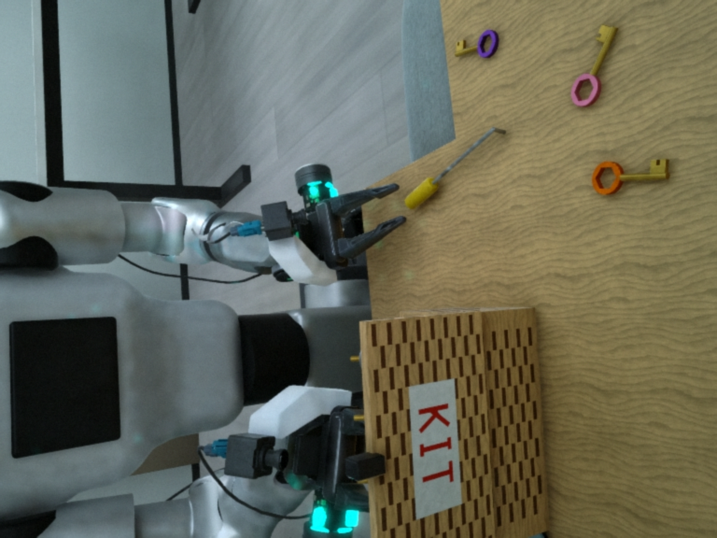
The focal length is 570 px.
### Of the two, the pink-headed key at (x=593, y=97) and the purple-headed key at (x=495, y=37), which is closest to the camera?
pink-headed key

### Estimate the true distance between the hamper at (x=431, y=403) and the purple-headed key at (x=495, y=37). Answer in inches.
11.8

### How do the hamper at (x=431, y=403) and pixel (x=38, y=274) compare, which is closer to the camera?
hamper at (x=431, y=403)

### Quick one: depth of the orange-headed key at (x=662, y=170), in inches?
13.5

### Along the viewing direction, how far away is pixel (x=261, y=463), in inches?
16.4

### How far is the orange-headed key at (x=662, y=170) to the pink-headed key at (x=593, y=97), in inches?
2.9

